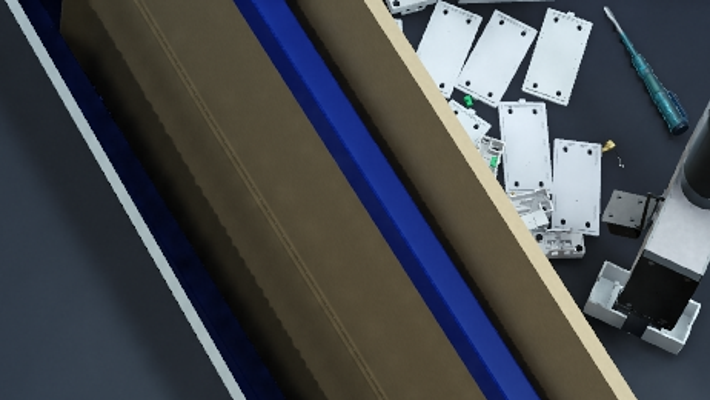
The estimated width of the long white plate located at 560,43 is 4 cm.
